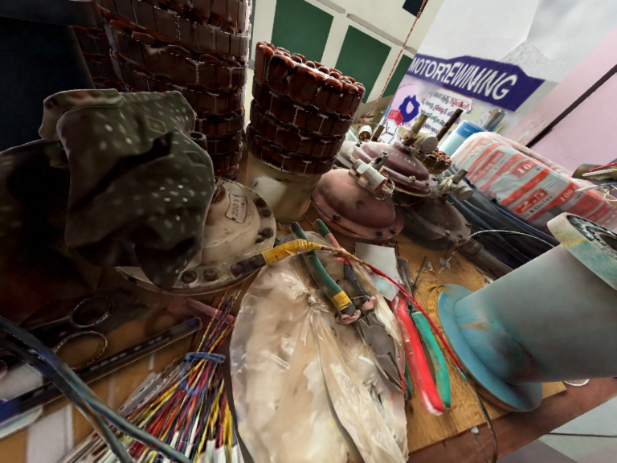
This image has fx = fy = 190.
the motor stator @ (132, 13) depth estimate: 13.9 cm
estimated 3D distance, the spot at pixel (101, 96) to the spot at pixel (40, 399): 17.5 cm
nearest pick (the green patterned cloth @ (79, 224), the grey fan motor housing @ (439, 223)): the green patterned cloth
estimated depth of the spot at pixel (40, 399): 11.3 cm
